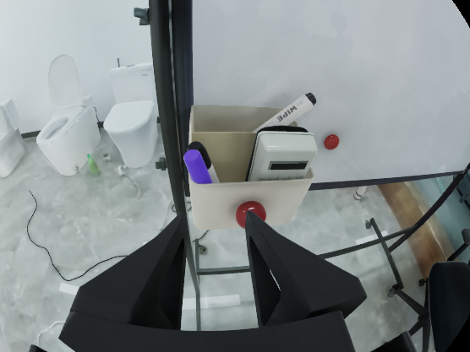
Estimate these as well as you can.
Operator: To aim at the white marker pen near 308,98, where should the TCP go, across and up or down? Measure in centimeters.
Robot: 10.0 cm right and 5.8 cm up.
Operator: Along the gripper's forward direction, how far do the fingertips have left to the dark metal board stand near 163,15? Measure in centimeters.
Robot: 11.1 cm.
Operator: If the gripper were to line up with the dark metal board stand near 163,15, would it shift left or right?
Robot: Left.
Operator: From where the fingers are now, what move reaches the point at 165,35? Give all three directions. Measure in centimeters.
Robot: 4.6 cm left, 11.9 cm up and 11.7 cm forward.
Operator: For alignment with the point at 314,118, is a rightward move of the end effector required? True or false?
Robot: True.
Operator: What's the distance between the gripper's fingertips and the point at 290,178? Measure in centimeters.
Robot: 10.3 cm.
Operator: To center the gripper's aim on the dark metal board stand near 163,15, which vertical direction in the camera picture?
Robot: Up.
Operator: Gripper-frame vertical error to the point at 314,118? Measure in centimeters.
Robot: 2.6 cm up.
